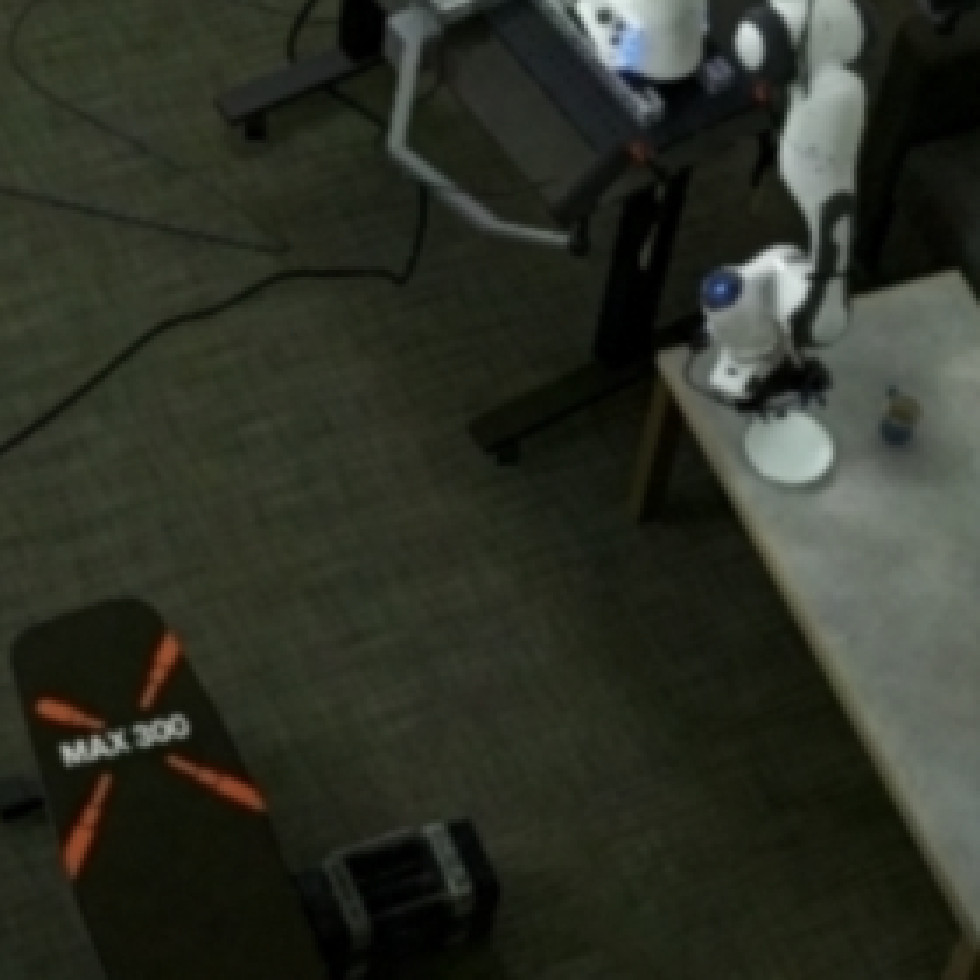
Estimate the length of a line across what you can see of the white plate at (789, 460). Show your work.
Physical size ~ 14.1 cm
Opposite edges: (745, 446), (833, 446)
Size in the image = 833 - 745 = 88 px
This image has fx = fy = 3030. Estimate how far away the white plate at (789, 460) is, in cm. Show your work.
Distance from the camera = focal length * physical size / size in the image = 3030 * 14.1 / 88 = 485.5 cm
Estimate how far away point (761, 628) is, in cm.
513.1
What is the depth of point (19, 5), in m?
5.842
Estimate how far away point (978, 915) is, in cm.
434.0
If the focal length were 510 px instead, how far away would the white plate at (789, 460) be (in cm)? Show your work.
Distance from the camera = focal length * physical size / size in the image = 510 * 14.1 / 88 = 81.7 cm
